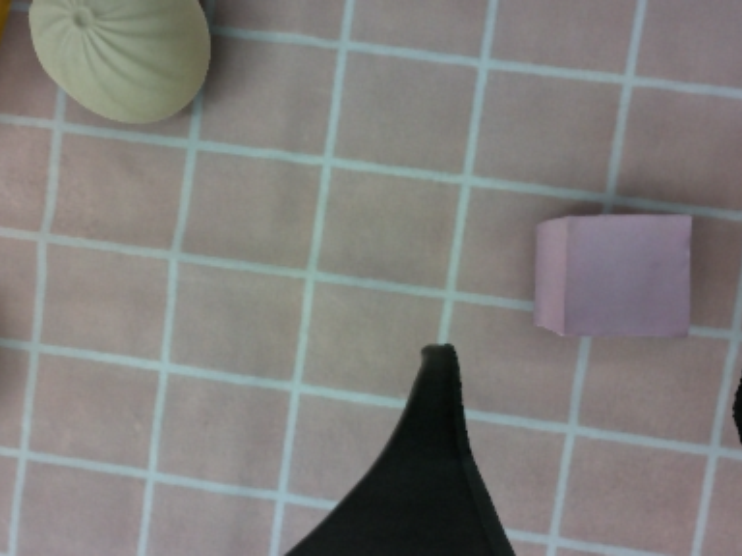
Your fingertips get to point (87, 433) if you move the hand one hundred forty-nine millimetres to the left, sixty-seven millimetres down and fifty-three millimetres forward.
The pink cube is located forty-five millimetres from the end effector's fingertips.
Laterally, point (640, 24) lies away from the gripper tips by thirty-nine millimetres to the right.
With the gripper as reference, point (113, 37) sits to the left.
The up/down move of the end effector in its own frame that lines it up with point (113, 37) is sixty-three millimetres up.
In the gripper's forward direction, the gap from the tips to point (113, 37) measures sixty-seven millimetres.
